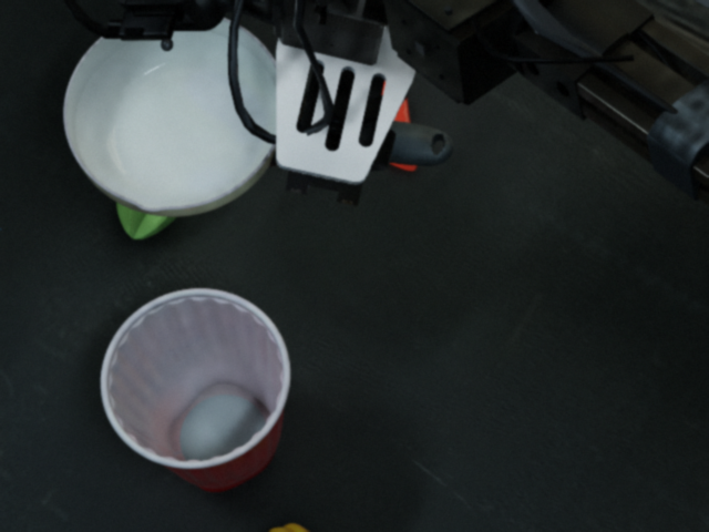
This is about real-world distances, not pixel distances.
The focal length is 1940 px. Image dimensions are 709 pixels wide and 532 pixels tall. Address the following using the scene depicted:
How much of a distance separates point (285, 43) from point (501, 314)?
0.29 m

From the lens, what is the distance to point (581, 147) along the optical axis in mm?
1178

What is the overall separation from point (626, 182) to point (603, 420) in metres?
0.15

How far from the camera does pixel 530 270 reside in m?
1.15

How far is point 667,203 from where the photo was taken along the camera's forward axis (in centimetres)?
116.0

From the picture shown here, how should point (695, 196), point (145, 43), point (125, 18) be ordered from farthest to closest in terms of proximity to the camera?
1. point (145, 43)
2. point (125, 18)
3. point (695, 196)

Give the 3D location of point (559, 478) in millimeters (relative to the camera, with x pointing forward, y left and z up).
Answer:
(1100, -116, -120)

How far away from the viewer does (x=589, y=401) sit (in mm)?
1116

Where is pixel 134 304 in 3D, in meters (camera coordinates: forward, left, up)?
(1.158, 0.131, -0.023)

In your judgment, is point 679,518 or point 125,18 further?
point 679,518

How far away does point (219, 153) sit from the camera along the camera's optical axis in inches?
40.96

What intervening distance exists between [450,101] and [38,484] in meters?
0.34

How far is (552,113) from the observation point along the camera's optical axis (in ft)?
3.90

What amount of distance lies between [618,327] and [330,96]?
1.039 ft

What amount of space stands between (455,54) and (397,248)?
43.4 cm

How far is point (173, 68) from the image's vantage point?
1.06 m

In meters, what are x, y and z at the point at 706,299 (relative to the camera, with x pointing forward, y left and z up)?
(1.135, -0.205, -0.020)

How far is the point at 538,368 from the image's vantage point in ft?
3.69

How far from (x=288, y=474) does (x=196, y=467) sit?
0.396 feet

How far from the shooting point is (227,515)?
110.4 cm

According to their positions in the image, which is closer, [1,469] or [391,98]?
[391,98]

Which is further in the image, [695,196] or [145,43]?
[145,43]

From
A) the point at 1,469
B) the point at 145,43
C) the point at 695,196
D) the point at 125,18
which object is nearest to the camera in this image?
the point at 695,196
